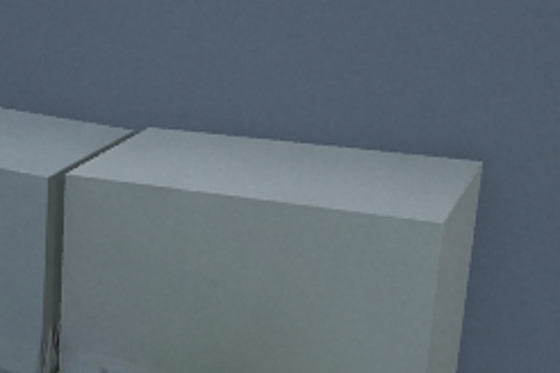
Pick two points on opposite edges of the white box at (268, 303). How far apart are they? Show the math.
Actual span ≈ 29.4 cm
Edges: (61, 278), (461, 328)
Apparent span = √((461 - 61)² + (328 - 278)²) = 403 px
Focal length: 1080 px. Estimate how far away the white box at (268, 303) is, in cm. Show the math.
Distance = focal length · actual span / apparent span = 1080 · 29.4 / 403 = 78.8 cm
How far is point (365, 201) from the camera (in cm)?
71.5
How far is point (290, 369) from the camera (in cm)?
74.9
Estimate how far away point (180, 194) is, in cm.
75.3
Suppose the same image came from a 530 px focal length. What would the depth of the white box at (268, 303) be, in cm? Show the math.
Distance = focal length · actual span / apparent span = 530 · 29.4 / 403 = 38.7 cm
